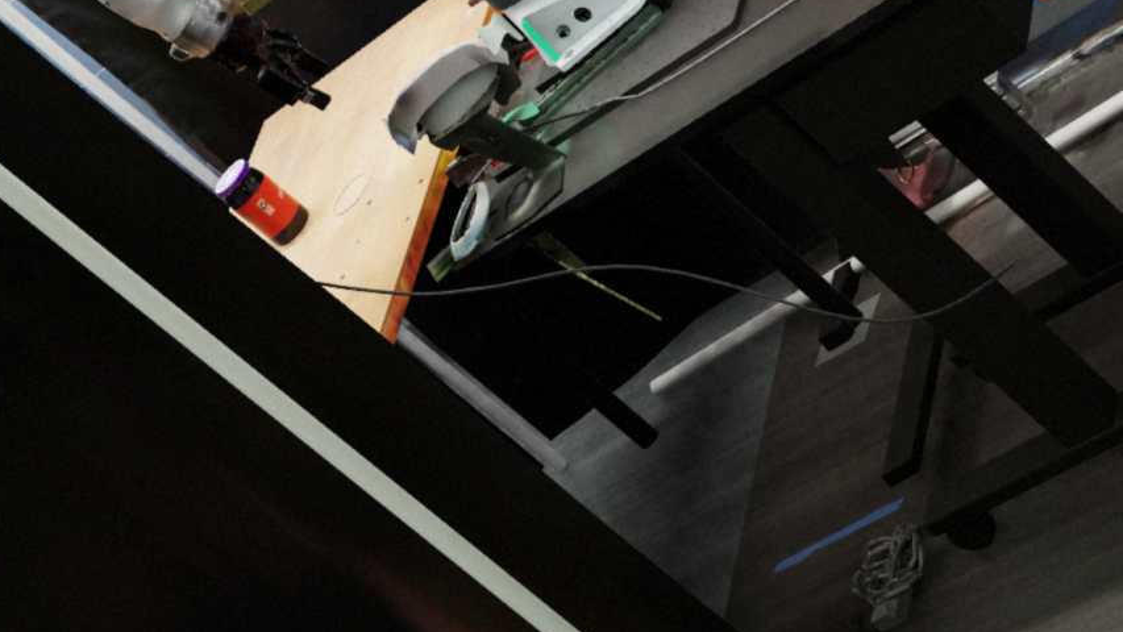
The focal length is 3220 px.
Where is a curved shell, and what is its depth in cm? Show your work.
Position in the image: (421, 109)
Endpoints: (398, 146), (520, 34)
Apparent span = sqrt((520 - 398)^2 + (146 - 34)^2) = 166 px
Physical span: about 22.2 cm
Depth = focal length * physical span / apparent span = 3220 * 22.2 / 166 = 430.6 cm
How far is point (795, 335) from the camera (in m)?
5.32
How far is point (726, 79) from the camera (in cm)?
396.7
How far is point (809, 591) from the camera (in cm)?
476.7
